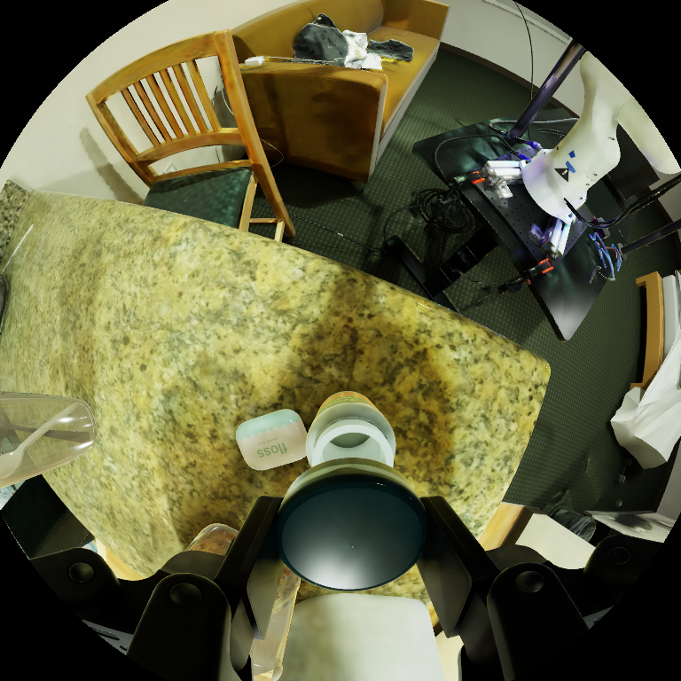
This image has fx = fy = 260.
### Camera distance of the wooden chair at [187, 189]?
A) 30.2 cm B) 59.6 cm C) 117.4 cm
B

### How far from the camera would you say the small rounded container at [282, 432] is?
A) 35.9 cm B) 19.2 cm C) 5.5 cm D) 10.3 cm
B

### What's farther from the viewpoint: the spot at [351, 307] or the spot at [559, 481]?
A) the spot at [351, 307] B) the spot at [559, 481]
B

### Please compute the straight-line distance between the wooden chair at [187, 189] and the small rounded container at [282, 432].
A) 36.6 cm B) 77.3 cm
B

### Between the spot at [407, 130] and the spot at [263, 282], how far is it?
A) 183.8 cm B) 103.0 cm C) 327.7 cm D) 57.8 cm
A

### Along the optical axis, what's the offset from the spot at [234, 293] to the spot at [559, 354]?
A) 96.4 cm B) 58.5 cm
A

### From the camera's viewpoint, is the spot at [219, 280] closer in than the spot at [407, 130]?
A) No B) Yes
B

